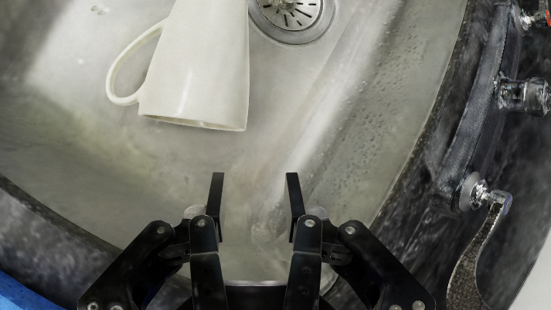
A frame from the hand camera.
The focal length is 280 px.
Should the jaws be shifted right to match up with the cream mug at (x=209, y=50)? Reply YES or NO.
NO
Should the jaws be shifted right to match up with pixel (x=523, y=120)? Reply YES or NO.
YES
Should the jaws be shifted right to match up with pixel (x=361, y=110)? Reply YES or NO.
YES
